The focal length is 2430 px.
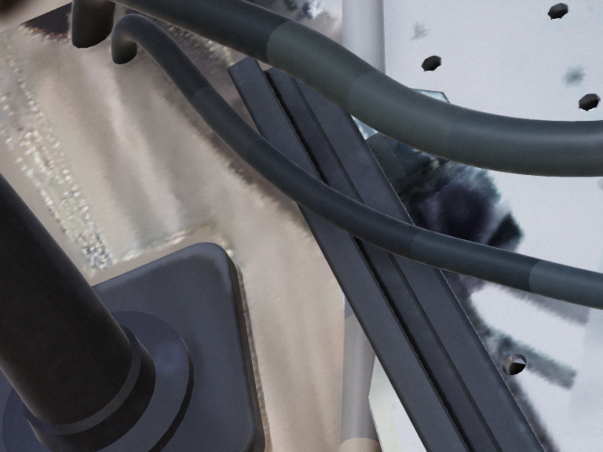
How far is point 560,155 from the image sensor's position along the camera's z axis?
56.4 cm

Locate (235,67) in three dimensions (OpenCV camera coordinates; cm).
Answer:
(-1.9, -4.6, 70.7)

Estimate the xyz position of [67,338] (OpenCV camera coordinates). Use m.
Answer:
(-0.062, 0.030, 0.642)

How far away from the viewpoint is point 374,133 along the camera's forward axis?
2.182ft

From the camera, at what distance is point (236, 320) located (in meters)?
0.684

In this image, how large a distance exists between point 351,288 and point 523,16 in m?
0.121

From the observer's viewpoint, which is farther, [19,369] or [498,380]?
[19,369]

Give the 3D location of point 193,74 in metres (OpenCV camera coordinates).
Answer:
(-0.031, -0.044, 0.709)

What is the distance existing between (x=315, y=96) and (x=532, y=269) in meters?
0.131

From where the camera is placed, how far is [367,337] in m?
0.622

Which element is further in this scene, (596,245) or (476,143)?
(596,245)

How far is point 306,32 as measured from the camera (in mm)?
641

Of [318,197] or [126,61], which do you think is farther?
[126,61]

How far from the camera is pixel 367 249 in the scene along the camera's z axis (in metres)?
0.652

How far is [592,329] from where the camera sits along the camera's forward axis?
2.052 ft

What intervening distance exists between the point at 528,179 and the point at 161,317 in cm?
11.4

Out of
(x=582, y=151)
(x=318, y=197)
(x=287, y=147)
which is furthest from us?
(x=287, y=147)

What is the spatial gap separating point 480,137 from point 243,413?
0.123m

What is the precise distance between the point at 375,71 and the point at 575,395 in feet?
0.317

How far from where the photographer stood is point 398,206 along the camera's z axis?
0.645 meters

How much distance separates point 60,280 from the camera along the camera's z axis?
0.637 m

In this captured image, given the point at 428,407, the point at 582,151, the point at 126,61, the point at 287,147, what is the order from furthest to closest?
the point at 126,61
the point at 287,147
the point at 428,407
the point at 582,151

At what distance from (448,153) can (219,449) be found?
11.8cm
